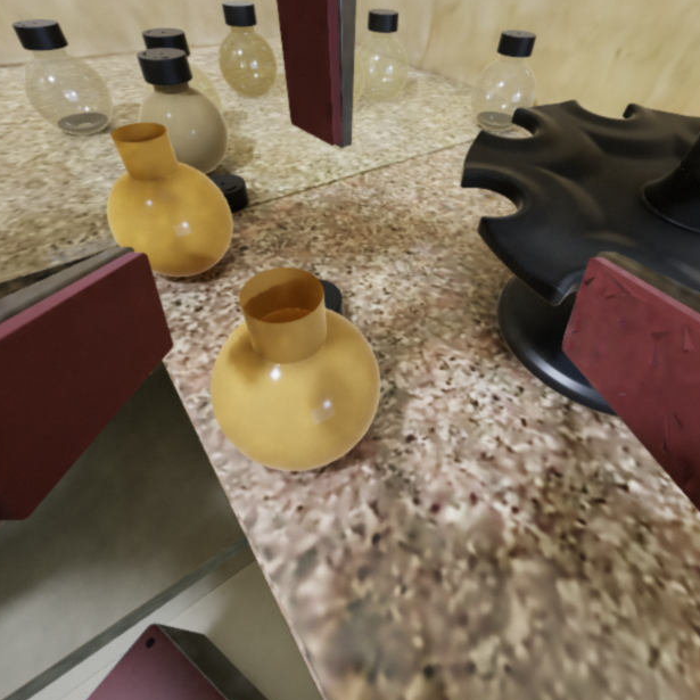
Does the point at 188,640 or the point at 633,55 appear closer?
the point at 633,55

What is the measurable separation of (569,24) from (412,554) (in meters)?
0.647

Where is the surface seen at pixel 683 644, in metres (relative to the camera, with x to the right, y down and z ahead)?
(0.138, 0.122, 0.151)

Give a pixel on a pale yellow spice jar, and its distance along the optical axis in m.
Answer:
[390,81], 0.526 m

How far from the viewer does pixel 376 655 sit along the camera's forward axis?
15.2 cm

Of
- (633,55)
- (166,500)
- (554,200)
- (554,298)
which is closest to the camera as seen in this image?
(554,298)

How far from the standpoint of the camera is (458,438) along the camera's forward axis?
21.1cm

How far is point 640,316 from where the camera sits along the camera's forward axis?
57 mm

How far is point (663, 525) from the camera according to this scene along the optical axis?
180 mm

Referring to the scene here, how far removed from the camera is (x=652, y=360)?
2.14 inches

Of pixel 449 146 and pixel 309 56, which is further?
pixel 449 146

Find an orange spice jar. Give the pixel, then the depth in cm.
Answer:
[181, 199], 25.1 cm

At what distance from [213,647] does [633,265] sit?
997 mm

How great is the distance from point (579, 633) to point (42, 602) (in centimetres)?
107.9

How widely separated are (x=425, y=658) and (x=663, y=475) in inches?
6.13

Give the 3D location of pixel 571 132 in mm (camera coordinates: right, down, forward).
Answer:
(139, -136, 225)

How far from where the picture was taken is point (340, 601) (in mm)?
164

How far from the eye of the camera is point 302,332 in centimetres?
14.2

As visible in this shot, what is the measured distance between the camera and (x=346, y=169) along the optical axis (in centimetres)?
42.0
